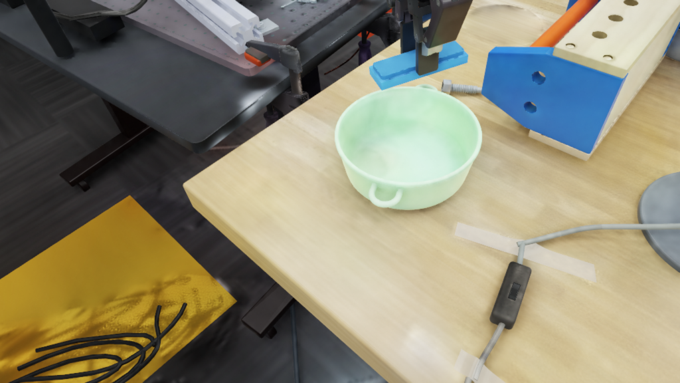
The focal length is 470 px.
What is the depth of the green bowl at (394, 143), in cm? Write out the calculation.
True span ≈ 15.3 cm
Opposite edges: (345, 168), (479, 123)
Apparent span = √((479 - 345)² + (168 - 123)²) = 141 px
Depth = focal length × true span / apparent span = 470 × 15.3 / 141 = 51.0 cm
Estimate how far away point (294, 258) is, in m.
0.47
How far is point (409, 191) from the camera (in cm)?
45.8
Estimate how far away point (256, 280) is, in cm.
134.1
